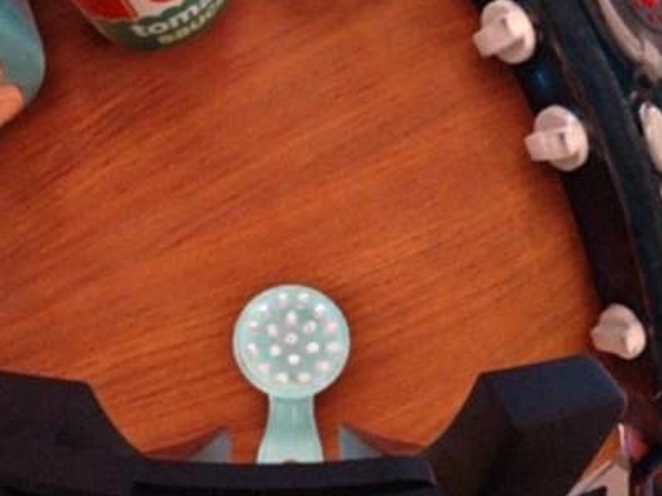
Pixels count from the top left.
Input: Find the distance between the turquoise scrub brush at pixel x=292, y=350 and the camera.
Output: The turquoise scrub brush at pixel x=292, y=350 sits 5.8 inches from the camera.
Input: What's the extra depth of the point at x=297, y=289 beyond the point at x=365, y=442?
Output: The difference in camera distance, the point at x=297, y=289 minus the point at x=365, y=442, is 1.8 inches.
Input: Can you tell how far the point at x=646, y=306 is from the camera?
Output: The camera is separated from the point at x=646, y=306 by 5.7 inches.
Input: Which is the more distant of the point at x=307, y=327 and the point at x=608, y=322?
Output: Between the point at x=307, y=327 and the point at x=608, y=322, the greater distance from the camera belongs to the point at x=608, y=322.
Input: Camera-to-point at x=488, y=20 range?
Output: The point at x=488, y=20 is at a depth of 5.8 inches.
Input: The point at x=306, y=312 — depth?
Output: The camera is separated from the point at x=306, y=312 by 6.0 inches.
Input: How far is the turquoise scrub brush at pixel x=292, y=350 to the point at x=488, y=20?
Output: The 3D distance between the turquoise scrub brush at pixel x=292, y=350 and the point at x=488, y=20 comes to 5.9 inches.
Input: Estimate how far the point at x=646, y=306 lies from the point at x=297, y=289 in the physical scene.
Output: distance from the point at x=297, y=289 to the point at x=646, y=306 is roughly 5.8 inches
